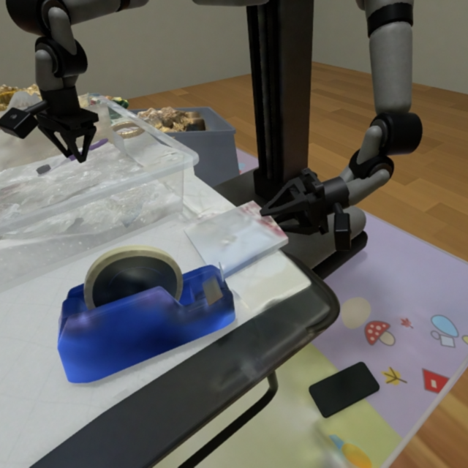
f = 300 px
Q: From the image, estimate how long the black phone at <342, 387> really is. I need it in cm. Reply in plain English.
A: Based on the photo, the length of the black phone at <342, 387> is estimated at 14.9 centimetres.
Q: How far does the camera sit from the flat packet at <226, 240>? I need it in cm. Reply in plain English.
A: In camera coordinates, the flat packet at <226, 240> has a depth of 45.5 centimetres.
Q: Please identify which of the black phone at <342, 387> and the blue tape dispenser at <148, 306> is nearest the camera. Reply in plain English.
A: Of the blue tape dispenser at <148, 306> and the black phone at <342, 387>, the one nearer the lens is the blue tape dispenser.
